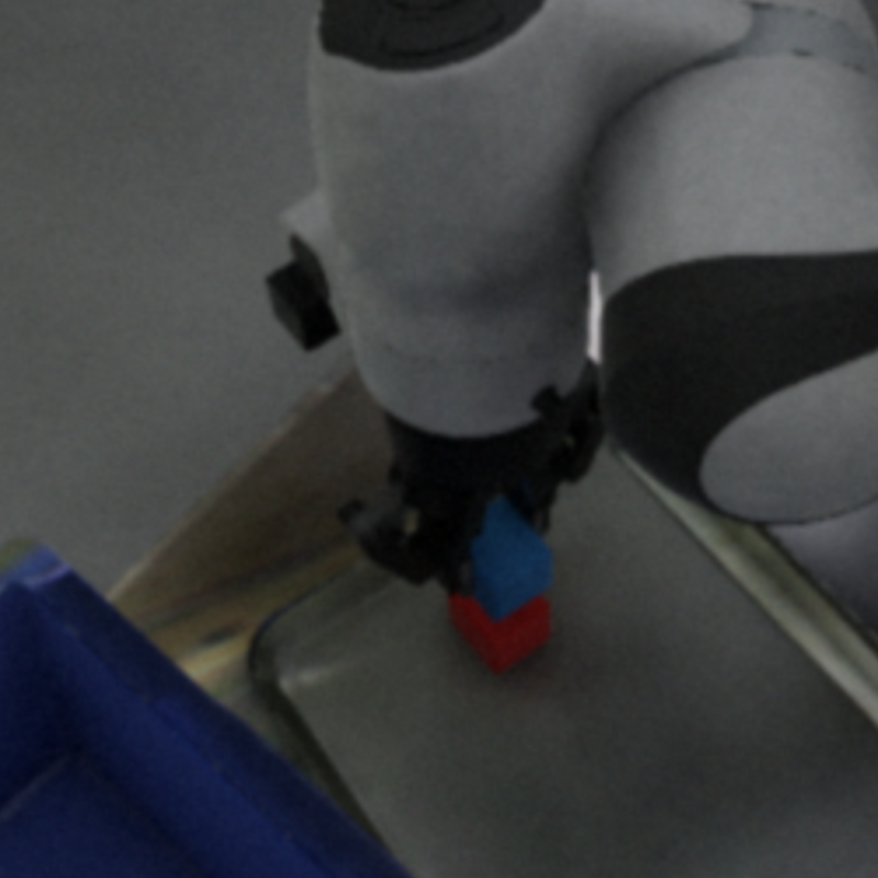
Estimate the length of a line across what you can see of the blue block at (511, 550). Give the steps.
Physical size ≈ 3.6 cm
Opposite edges: (475, 581), (535, 531)
Apparent size = sqrt((535 - 475)^2 + (581 - 531)^2) = 78 px
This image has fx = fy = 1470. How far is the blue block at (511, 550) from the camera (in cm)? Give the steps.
Distance from the camera = focal length * physical size / apparent size = 1470 * 3.6 / 78 = 67.8 cm
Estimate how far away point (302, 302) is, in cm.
58.0
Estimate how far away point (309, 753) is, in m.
0.717
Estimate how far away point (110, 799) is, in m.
0.742
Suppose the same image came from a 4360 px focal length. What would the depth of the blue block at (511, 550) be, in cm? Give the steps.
Distance from the camera = focal length * physical size / apparent size = 4360 * 3.6 / 78 = 201.2 cm
